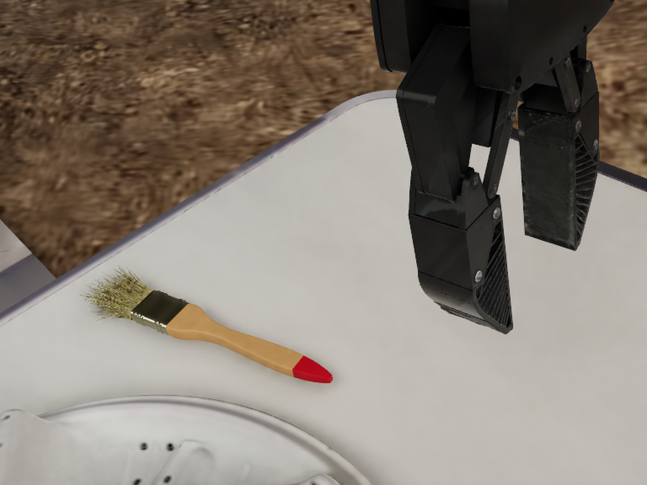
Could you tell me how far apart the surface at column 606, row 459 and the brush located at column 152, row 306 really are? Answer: roughly 25.8 centimetres
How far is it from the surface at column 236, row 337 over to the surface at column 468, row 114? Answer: My estimate is 20.8 centimetres.
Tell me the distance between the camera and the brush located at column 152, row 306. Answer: 46.7 centimetres from the camera.
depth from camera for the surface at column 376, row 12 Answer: Estimated at 27.1 centimetres.
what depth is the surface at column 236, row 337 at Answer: The depth is 43.8 centimetres.
